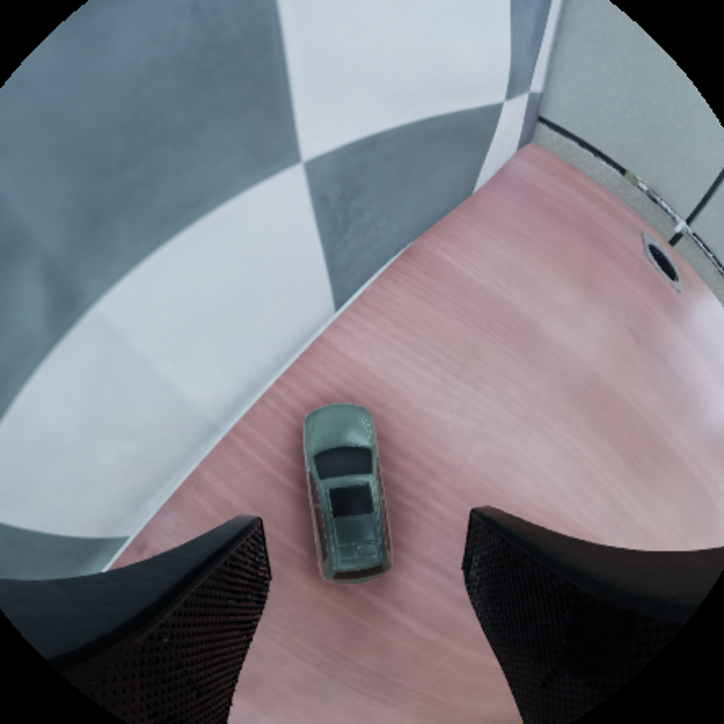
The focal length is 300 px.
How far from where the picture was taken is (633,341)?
0.152 m

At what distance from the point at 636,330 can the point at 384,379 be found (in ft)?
0.656

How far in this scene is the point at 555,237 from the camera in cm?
18.6

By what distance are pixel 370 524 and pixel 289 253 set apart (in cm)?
9.6

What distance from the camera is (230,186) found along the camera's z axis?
67mm

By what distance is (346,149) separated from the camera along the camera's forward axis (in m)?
0.089

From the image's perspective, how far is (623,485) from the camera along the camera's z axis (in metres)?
0.111

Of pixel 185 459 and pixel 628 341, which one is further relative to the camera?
pixel 628 341

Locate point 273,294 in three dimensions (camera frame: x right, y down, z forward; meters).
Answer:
(-0.033, -0.025, 0.105)

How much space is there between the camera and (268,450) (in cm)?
11.3

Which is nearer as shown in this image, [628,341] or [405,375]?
[405,375]

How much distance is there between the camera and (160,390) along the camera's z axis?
3.18 inches

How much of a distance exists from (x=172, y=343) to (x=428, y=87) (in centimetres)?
14.0

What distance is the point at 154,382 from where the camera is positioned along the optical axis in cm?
7.7

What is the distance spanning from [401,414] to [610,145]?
1.401 feet

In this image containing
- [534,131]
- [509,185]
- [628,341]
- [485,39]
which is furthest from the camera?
[534,131]

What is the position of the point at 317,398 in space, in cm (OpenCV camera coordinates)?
(-1.9, 1.5, 12.4)
